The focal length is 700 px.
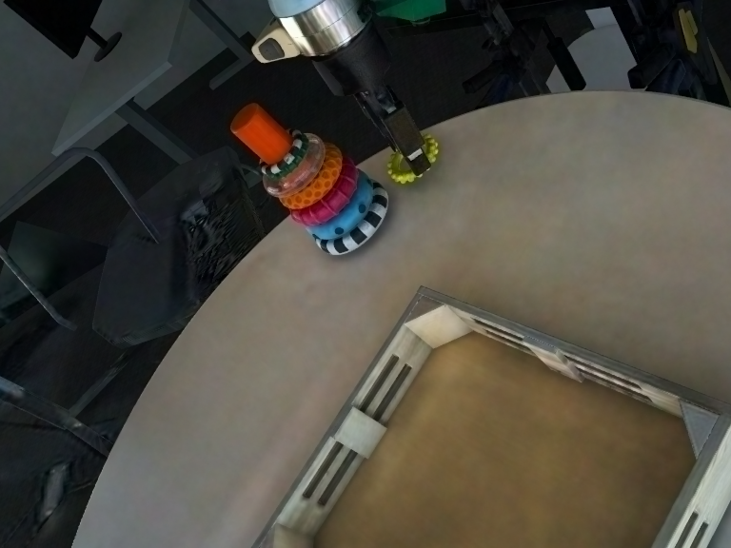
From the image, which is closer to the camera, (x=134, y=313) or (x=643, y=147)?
(x=643, y=147)

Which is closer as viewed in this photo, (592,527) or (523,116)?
(592,527)

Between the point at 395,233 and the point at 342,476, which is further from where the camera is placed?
the point at 395,233

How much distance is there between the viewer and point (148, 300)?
183.6cm

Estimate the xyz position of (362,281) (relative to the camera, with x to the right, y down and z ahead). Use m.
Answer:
(-0.003, 0.008, 0.787)

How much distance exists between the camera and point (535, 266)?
638 millimetres

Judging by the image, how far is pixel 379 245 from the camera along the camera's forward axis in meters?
0.80

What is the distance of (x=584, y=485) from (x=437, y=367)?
7.35 inches

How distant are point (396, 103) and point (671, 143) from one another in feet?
0.88

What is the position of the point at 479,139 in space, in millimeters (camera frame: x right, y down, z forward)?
(131, -154, 793)

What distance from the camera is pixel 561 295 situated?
60.2 cm

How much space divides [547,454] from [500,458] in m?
0.04

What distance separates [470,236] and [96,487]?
0.57 metres

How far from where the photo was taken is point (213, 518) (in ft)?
2.39

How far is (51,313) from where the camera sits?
2.10 m

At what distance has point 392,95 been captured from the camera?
29.29 inches

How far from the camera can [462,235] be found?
72.4cm
